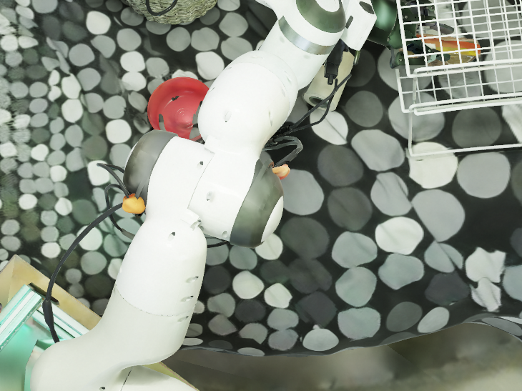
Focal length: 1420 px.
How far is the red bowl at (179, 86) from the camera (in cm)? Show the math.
Real size ≈ 8.9 cm
Edges: (148, 102), (196, 110)
Apparent size = √((196 - 148)² + (110 - 102)²) = 49 px
Depth = focal length · real size / apparent size = 1420 · 8.9 / 49 = 257.9 cm
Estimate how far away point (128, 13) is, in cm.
256.4
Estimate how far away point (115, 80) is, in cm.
250.0
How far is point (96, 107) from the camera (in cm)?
247.9
